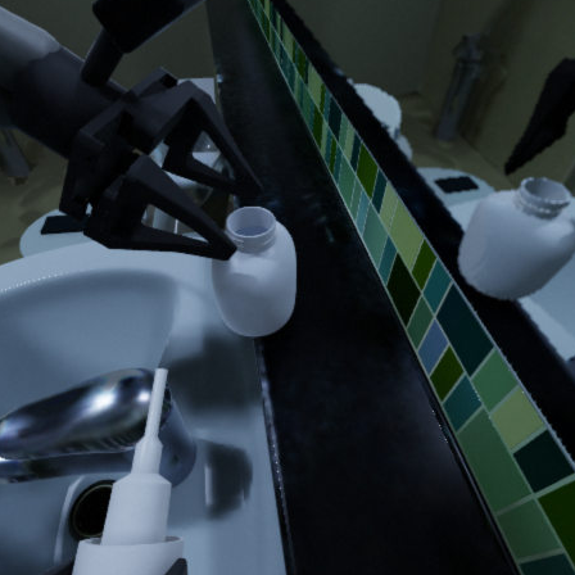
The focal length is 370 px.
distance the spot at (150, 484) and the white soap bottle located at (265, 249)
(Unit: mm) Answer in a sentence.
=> They're about 156 mm apart.
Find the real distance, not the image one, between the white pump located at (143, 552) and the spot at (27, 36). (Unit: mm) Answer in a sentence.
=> They're about 252 mm apart.
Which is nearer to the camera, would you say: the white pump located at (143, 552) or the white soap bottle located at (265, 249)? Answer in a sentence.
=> The white pump is closer to the camera.
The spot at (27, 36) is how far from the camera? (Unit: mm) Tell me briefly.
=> Roughly 193 mm.
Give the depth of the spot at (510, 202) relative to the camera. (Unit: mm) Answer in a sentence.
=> That's 175 mm.
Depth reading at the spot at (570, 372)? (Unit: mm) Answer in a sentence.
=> It's roughly 156 mm from the lens.
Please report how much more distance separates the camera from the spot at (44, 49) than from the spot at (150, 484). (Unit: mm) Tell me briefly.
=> Around 36 mm deeper.
